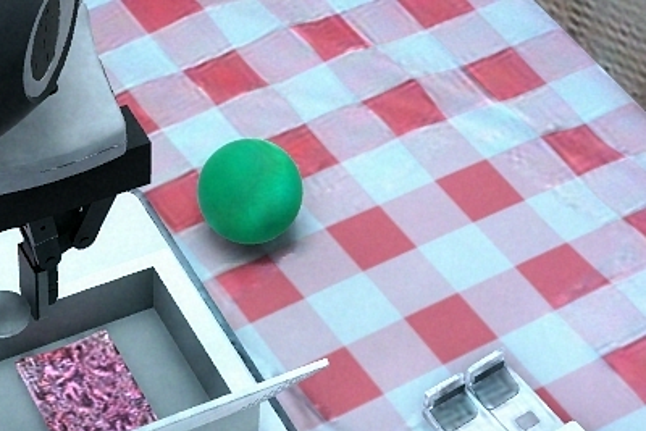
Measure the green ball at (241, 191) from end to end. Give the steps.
Real size ≈ 6.2 cm
Endpoints: (197, 191), (303, 191)
Size in the image = 303 − 197 = 106 px
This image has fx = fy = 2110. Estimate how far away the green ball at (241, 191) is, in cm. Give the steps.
Depth = focal length × real size ÷ size in the image = 2110 × 6.2 ÷ 106 = 123.4 cm
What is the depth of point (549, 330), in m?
1.227
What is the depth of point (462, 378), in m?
1.183
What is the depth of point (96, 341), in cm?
119.6
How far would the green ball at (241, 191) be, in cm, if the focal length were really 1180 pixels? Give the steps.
Depth = focal length × real size ÷ size in the image = 1180 × 6.2 ÷ 106 = 69.0 cm
